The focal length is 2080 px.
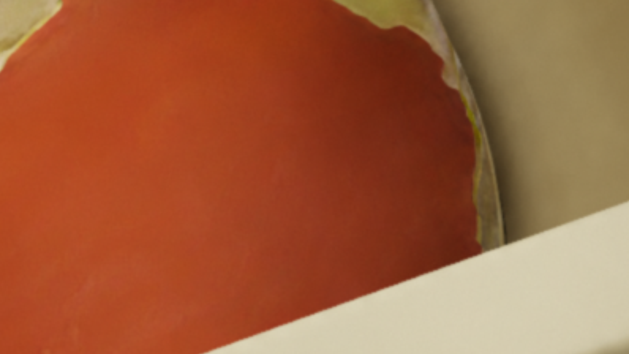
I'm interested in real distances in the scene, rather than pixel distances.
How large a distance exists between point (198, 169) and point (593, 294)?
0.639 feet

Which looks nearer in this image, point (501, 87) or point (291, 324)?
point (291, 324)

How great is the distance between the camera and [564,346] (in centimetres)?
15.4

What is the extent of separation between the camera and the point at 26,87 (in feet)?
1.20

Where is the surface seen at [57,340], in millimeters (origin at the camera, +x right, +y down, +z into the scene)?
(-42, 27, 337)

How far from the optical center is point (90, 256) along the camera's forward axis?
343mm

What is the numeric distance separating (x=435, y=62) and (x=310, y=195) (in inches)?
1.20

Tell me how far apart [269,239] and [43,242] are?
1.59 inches

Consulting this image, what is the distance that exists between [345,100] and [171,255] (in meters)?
0.04

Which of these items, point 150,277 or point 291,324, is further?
point 150,277

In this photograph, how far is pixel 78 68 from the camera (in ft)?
1.20

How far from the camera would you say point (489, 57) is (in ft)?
1.17

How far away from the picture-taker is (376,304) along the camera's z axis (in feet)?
0.53

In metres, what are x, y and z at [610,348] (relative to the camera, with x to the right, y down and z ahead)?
(0.022, 0.013, 0.153)

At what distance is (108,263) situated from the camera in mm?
341

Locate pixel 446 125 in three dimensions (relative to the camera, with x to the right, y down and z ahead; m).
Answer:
(0.021, -0.008, 0.336)

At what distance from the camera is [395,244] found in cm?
32.7

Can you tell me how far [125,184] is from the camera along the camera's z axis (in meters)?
0.35

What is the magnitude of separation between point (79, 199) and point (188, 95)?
2.6 cm

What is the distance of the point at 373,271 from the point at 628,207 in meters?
0.17
